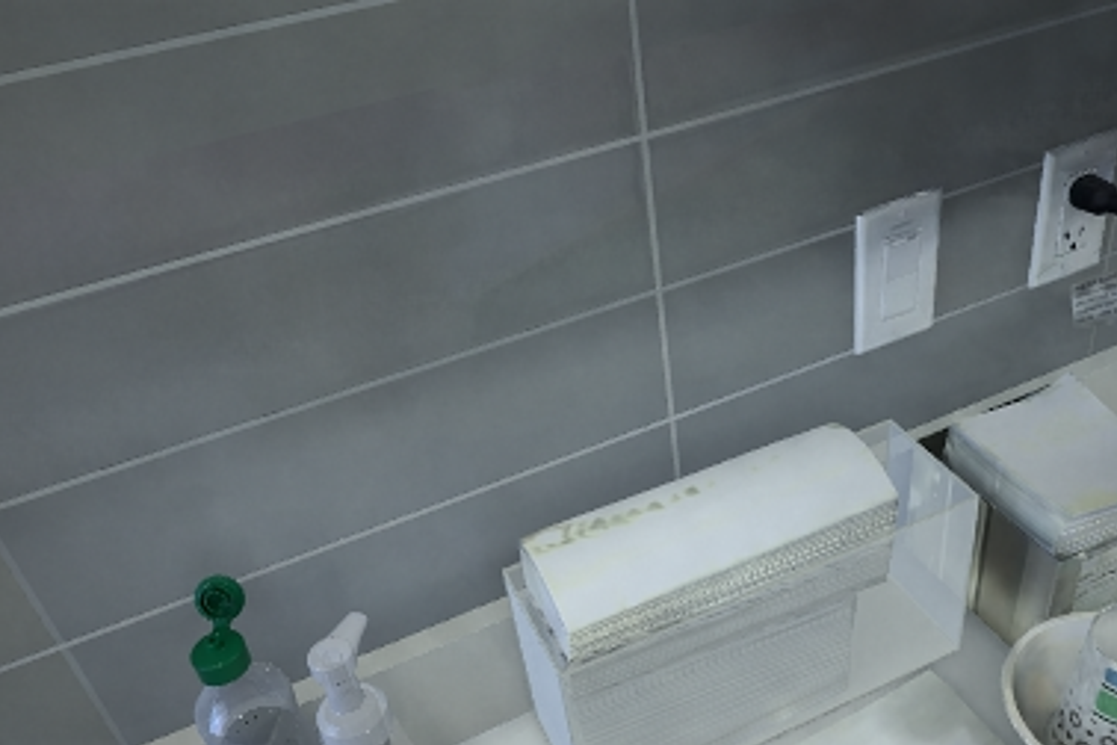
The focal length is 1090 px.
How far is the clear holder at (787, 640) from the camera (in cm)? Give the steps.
True span ≈ 32.5 cm
Edges: (532, 702), (975, 530)
Span in the image = √((975 - 532)² + (702 - 530)²) = 475 px
Distance from the camera = focal length · true span / span in the image = 1090 · 32.5 / 475 = 74.6 cm
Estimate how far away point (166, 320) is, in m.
0.561
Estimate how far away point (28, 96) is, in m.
0.481
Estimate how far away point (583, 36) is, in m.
0.586
